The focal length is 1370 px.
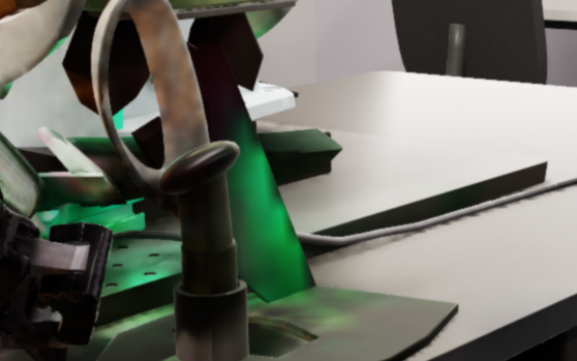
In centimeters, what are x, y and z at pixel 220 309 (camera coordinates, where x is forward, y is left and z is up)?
(59.5, 2.9, -5.5)

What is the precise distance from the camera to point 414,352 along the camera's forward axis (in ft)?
2.03

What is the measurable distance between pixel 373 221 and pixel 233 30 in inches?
7.37

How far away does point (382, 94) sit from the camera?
1377 millimetres

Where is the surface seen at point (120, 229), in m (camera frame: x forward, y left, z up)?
(0.758, 0.091, -0.026)

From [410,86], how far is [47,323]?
93.6cm

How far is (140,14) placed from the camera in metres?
0.58

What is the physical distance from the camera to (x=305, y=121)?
123.2 cm

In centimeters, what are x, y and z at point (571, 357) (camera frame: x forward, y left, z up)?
(89.8, -18.6, -11.6)

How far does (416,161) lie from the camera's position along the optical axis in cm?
96.3

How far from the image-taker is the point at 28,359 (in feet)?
2.07

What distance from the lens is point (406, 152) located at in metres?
1.00

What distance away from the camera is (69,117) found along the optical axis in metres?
0.78

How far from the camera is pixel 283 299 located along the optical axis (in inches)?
27.18

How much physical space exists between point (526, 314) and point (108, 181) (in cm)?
22.1

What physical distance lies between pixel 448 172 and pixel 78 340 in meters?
0.44

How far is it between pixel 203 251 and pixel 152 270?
12.4 centimetres
